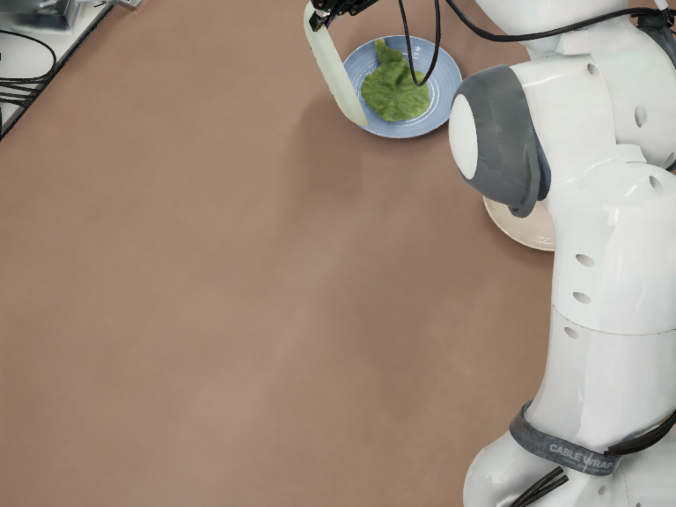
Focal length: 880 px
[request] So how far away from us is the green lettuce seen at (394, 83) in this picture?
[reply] About 1.40 m
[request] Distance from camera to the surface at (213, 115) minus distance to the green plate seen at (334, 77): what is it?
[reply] About 0.20 m
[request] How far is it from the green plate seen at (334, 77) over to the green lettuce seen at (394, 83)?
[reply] About 0.22 m
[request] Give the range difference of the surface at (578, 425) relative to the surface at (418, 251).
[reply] About -0.59 m
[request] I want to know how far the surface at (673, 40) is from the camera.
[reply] About 0.69 m
